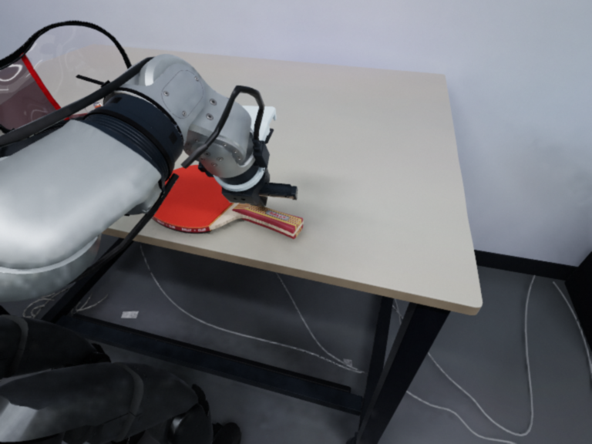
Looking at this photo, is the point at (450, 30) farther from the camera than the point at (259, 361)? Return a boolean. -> false
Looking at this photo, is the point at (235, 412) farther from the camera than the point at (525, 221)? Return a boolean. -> false
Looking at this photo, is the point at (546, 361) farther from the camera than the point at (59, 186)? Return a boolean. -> true
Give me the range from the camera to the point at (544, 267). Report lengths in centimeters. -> 134.0
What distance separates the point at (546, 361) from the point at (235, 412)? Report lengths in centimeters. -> 103.4
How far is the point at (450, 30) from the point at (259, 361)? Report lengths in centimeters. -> 115.2
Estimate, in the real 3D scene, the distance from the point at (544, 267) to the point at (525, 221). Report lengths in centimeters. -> 25.8
